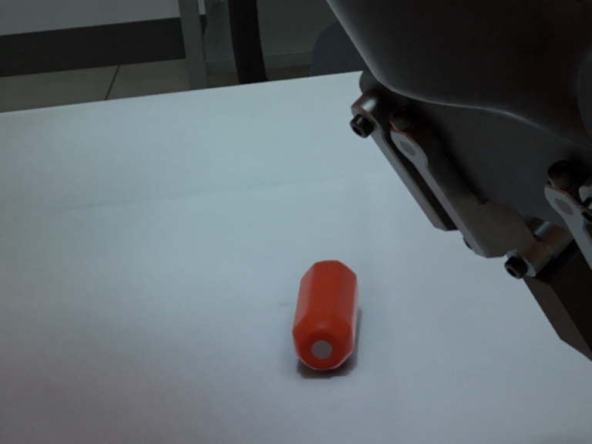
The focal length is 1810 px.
need width of the red stick
approximately 1.9cm
